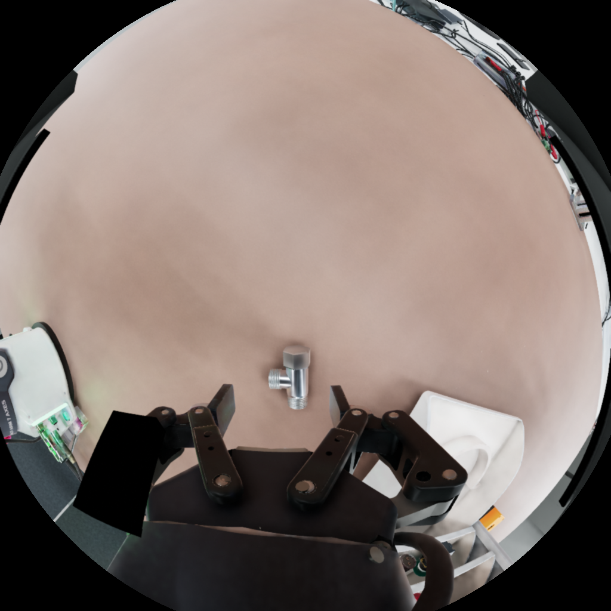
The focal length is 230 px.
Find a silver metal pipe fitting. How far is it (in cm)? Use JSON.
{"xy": [297, 369], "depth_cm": 19.1}
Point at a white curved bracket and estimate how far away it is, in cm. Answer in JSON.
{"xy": [476, 475], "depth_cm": 21.1}
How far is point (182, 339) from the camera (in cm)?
20.8
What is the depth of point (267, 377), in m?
0.215
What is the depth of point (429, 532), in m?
0.233
